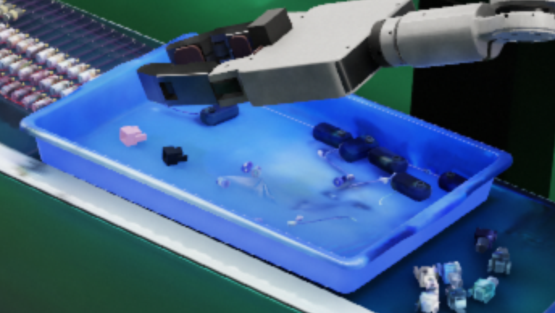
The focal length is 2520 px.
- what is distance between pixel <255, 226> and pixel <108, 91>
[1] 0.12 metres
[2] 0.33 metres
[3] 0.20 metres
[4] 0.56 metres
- [2]
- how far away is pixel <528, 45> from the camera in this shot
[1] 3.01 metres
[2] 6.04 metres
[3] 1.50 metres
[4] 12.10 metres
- [1]
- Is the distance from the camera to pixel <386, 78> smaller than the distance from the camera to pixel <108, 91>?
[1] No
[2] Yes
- [1]
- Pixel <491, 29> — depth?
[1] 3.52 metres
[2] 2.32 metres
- [2]
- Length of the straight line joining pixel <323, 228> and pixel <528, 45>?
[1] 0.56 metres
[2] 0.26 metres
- [1]
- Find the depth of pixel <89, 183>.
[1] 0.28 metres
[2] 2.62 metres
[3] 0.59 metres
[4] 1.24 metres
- [2]
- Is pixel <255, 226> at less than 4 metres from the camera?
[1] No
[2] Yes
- [2]
